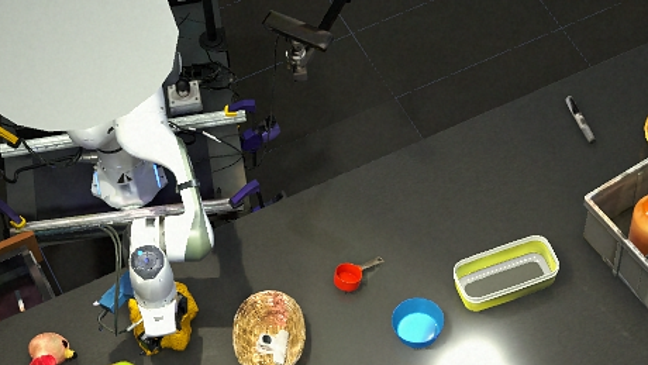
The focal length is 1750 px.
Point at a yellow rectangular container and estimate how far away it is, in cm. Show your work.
Location: (479, 281)
Opposite edges: (458, 290), (556, 255)
Size in pixels = sqrt((556 - 458)**2 + (290 - 255)**2) = 104 px
Real size ~ 24.6 cm
Depth = focal length * real size / size in pixels = 1750 * 24.6 / 104 = 413.9 cm
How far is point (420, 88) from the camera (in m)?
5.55
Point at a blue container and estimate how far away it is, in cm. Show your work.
Location: (427, 317)
Opposite edges: (400, 304), (435, 339)
Size in pixels = sqrt((435 - 400)**2 + (339 - 304)**2) = 49 px
Real size ~ 11.3 cm
Depth = focal length * real size / size in pixels = 1750 * 11.3 / 49 = 403.6 cm
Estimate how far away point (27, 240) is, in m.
4.25
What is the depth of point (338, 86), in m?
5.56
